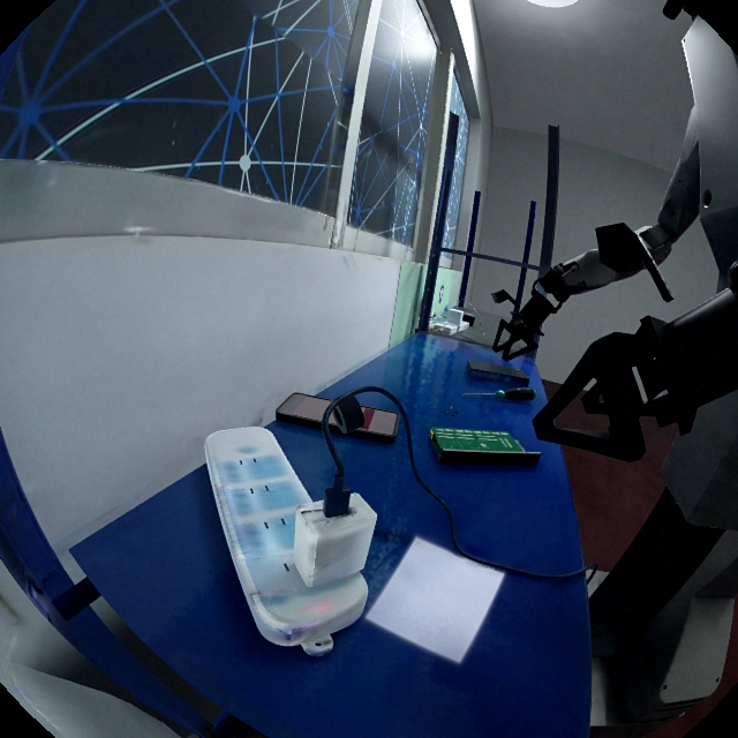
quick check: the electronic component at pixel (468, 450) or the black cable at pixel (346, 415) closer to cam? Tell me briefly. The black cable, I think.
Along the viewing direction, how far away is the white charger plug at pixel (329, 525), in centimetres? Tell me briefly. That's 16.7 cm.
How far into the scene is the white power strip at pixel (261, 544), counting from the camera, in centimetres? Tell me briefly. Depth: 20.3 cm.
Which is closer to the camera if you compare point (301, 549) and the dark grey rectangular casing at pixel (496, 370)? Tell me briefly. Point (301, 549) is closer to the camera.
